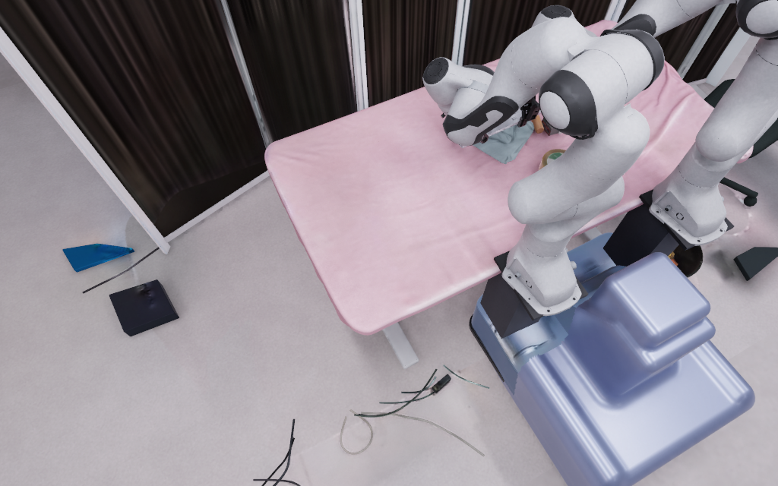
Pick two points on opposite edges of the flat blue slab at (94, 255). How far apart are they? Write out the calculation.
Real span: about 28.1 cm
Edges: (68, 260), (133, 250)
Span in pixels = sqrt((133 - 68)^2 + (260 - 250)^2) = 66 px
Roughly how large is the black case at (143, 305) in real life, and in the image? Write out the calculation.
Real span: about 19.6 cm
Edges: (136, 286), (152, 328)
Span in pixels = sqrt((152 - 136)^2 + (328 - 286)^2) = 45 px
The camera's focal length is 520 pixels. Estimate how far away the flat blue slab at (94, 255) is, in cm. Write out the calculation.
Depth = focal length * real span / span in pixels = 520 * 28.1 / 66 = 221.4 cm
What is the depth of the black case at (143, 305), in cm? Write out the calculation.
Depth = focal length * real span / span in pixels = 520 * 19.6 / 45 = 226.5 cm
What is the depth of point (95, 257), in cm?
228.3
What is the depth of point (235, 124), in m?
2.104
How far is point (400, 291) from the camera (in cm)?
140.0
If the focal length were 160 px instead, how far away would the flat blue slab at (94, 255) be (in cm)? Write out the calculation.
Depth = focal length * real span / span in pixels = 160 * 28.1 / 66 = 68.1 cm
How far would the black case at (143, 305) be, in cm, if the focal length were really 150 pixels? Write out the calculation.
Depth = focal length * real span / span in pixels = 150 * 19.6 / 45 = 65.3 cm
